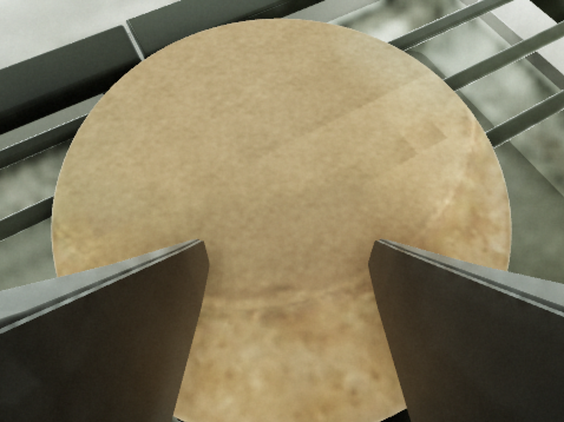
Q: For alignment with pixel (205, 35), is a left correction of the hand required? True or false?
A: true
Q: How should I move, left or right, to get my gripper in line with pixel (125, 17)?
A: left
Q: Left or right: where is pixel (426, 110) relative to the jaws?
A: right
